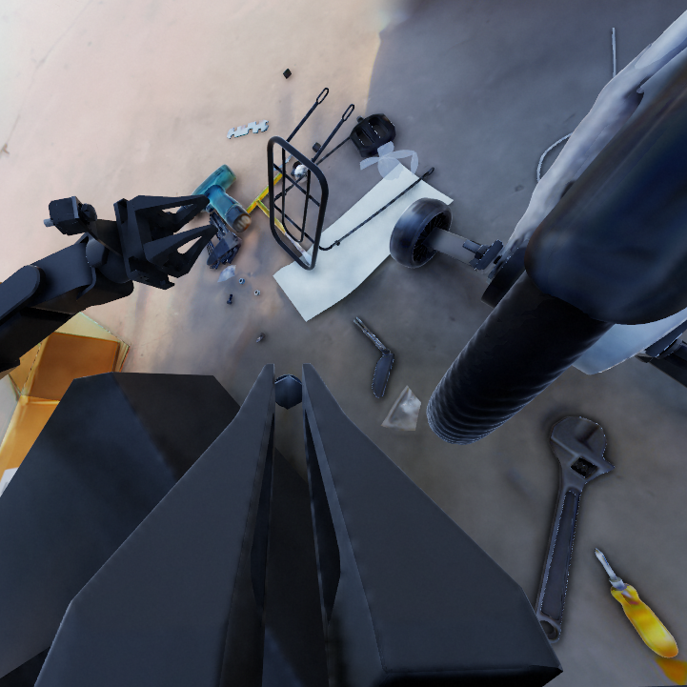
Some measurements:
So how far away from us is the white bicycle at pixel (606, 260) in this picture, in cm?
I'd say 13.5 cm.
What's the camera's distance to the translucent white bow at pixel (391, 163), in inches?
It's about 21.1 in away.
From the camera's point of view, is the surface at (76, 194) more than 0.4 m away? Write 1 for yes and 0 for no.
1
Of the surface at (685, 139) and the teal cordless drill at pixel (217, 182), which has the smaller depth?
Closer: the surface at (685, 139)
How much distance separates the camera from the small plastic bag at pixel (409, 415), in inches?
19.8 in from the camera.
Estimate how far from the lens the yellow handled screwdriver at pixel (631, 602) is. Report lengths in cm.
Estimated at 41.9 cm.
